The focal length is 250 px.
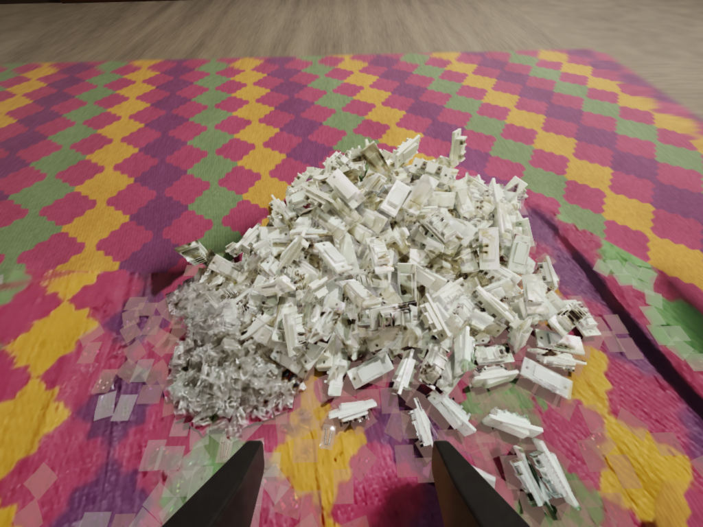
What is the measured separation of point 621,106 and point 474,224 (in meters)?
0.732

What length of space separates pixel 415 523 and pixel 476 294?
0.847ft

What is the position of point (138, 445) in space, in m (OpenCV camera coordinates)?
(-0.243, 0.208, 0.290)

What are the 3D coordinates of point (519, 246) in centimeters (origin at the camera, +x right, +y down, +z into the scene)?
(23.6, -2.4, 35.7)

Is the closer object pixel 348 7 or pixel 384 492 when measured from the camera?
pixel 384 492

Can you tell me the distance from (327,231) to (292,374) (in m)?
0.187

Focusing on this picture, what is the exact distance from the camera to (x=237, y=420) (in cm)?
29.6

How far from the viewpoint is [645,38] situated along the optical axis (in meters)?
0.944

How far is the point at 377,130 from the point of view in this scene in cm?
63.5

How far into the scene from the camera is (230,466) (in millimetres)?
62

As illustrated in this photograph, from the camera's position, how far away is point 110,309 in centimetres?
38.2

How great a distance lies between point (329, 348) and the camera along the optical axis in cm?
31.8

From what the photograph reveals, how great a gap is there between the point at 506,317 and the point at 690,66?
1228 mm

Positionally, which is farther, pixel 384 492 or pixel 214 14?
pixel 214 14

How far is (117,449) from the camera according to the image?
0.946ft

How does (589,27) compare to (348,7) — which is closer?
(589,27)

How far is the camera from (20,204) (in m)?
0.508
